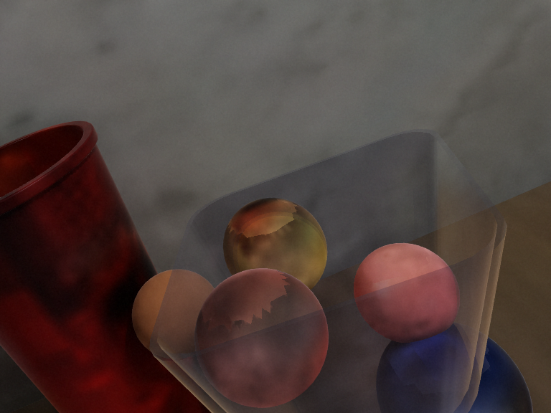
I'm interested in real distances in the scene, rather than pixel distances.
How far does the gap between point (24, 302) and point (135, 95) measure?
0.115 metres

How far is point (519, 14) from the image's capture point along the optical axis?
281mm

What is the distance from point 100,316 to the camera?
0.192 meters

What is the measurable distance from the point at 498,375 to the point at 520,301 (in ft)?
0.333

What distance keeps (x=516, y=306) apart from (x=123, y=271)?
162 mm

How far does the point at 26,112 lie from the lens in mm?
253

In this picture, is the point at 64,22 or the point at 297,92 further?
the point at 297,92

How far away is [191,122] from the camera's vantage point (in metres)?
0.269

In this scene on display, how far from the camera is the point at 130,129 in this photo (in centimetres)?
26.5

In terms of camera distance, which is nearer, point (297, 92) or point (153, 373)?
point (153, 373)

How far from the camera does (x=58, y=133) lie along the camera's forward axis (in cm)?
22.3

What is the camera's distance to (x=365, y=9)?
26.6cm

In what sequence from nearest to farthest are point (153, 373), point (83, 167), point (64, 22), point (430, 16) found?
1. point (83, 167)
2. point (153, 373)
3. point (64, 22)
4. point (430, 16)

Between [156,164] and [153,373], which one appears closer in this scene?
[153,373]

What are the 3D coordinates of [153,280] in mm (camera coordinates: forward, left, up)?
(186, 40, -24)

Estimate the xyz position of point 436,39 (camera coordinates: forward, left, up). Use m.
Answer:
(0.277, -0.079, 0.082)

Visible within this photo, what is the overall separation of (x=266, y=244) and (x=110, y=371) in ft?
0.243

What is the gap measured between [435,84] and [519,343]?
0.133m

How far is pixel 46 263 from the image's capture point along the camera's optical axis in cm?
17.7

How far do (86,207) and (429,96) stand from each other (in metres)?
0.183

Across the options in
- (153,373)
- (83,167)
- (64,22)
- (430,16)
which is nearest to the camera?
(83,167)

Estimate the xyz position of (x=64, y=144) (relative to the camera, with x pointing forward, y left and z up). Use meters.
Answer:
(0.225, 0.084, 0.025)

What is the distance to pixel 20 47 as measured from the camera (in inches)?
9.59
